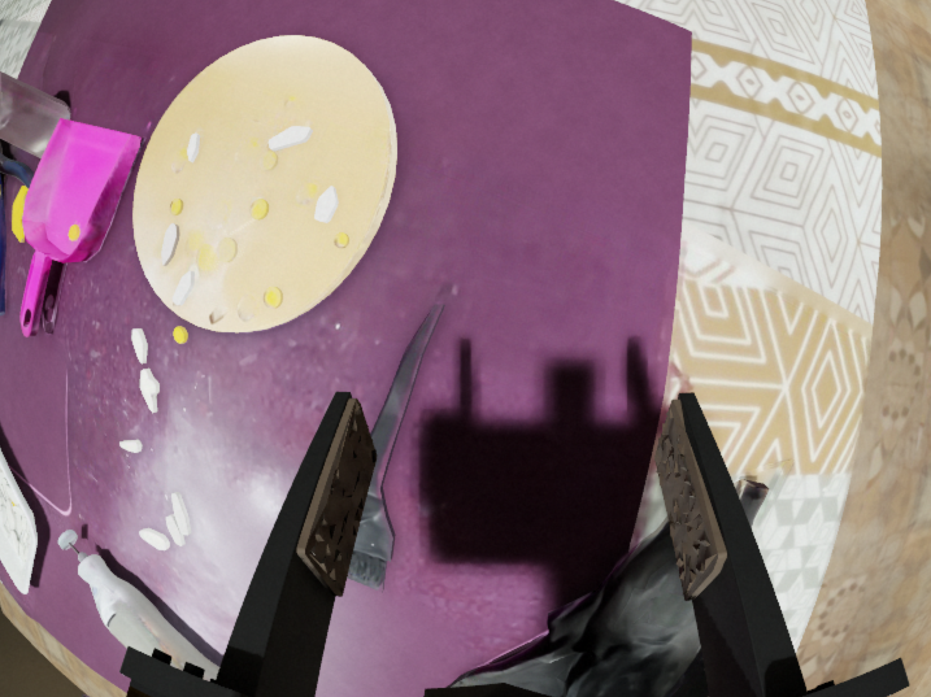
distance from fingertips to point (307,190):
20.9 centimetres
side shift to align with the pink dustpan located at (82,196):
left: 37.2 centimetres
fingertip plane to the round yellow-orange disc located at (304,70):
21.7 centimetres
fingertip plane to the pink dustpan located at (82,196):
18.6 centimetres
